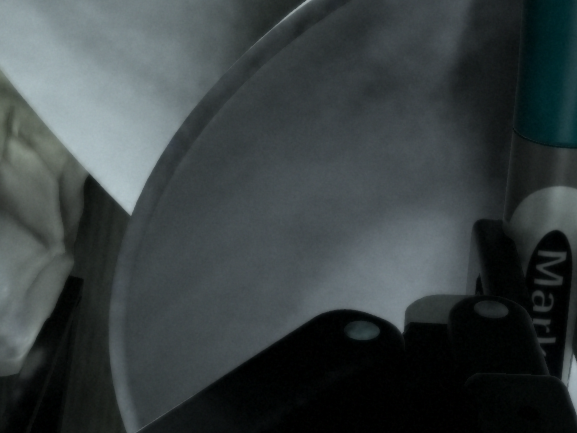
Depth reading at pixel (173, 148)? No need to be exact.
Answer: 12cm
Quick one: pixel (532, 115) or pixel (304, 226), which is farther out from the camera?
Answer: Pixel (304, 226)
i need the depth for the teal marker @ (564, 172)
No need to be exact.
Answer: 15cm
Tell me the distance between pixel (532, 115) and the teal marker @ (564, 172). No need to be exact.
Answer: 1cm
